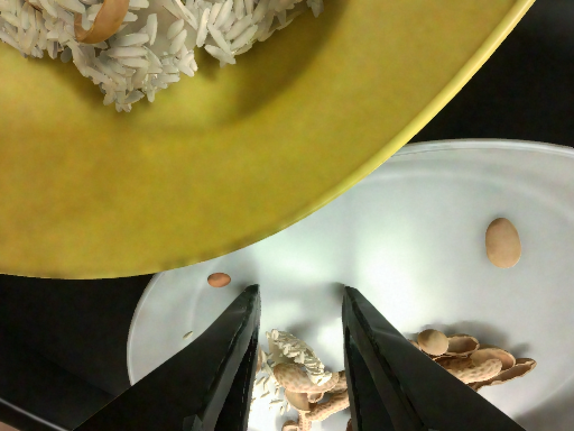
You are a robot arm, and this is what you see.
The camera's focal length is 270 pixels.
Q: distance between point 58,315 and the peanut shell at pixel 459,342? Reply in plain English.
About 6 inches.
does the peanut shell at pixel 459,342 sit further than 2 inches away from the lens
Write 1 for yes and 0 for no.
1
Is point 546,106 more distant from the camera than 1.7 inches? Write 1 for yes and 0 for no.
1
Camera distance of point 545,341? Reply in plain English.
I'd say 4 inches.
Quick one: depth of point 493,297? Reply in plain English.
Somewhere near 4 inches.
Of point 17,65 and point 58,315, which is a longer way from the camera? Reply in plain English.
It would be point 58,315.
